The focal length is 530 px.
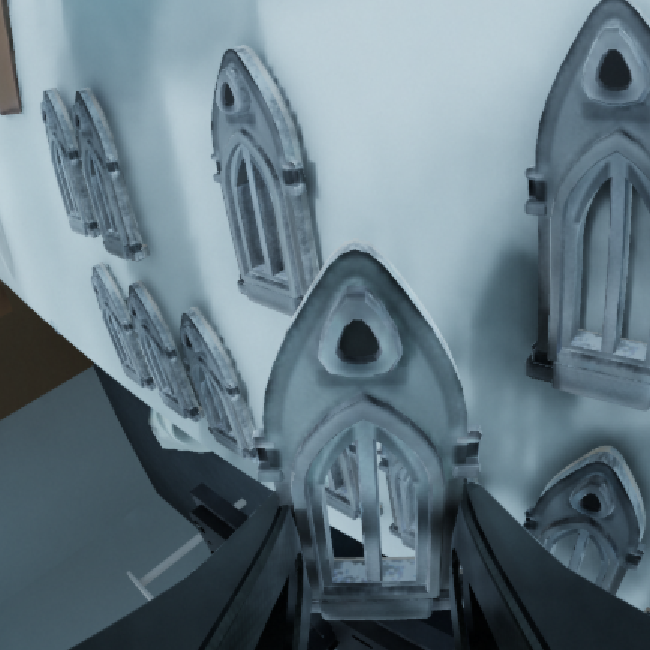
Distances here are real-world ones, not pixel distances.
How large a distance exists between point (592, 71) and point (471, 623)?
3.66 inches

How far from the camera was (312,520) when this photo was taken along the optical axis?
3.49 inches

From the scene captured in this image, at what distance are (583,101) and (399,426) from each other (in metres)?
0.06

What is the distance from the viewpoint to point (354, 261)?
0.07 metres

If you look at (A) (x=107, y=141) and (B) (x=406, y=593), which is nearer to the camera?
(B) (x=406, y=593)

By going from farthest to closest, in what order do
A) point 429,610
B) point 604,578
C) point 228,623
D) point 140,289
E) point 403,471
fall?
point 140,289
point 403,471
point 604,578
point 429,610
point 228,623

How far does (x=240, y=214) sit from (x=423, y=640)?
0.23 metres

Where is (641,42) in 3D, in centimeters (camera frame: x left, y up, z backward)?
(-4.8, 4.1, -6.2)

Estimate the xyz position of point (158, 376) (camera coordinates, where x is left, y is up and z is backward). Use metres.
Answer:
(0.090, -0.030, -0.281)

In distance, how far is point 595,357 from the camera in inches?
3.84

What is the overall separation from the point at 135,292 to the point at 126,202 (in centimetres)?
4.7

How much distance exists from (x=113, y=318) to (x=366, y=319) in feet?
0.81

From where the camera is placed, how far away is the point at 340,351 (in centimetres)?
7.2

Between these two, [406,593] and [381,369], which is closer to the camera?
[381,369]

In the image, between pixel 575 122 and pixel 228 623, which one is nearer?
pixel 228 623

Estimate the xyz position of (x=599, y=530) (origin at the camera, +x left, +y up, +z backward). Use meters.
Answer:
(-0.068, -0.056, -0.119)

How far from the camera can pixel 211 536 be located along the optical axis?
14.03 inches

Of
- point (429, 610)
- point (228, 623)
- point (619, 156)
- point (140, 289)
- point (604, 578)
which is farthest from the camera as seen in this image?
point (140, 289)

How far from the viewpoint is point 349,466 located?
0.607ft

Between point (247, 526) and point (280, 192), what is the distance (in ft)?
0.28

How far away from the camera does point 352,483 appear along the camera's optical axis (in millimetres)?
190

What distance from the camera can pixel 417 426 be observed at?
0.08m

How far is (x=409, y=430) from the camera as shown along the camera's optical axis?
0.253 ft
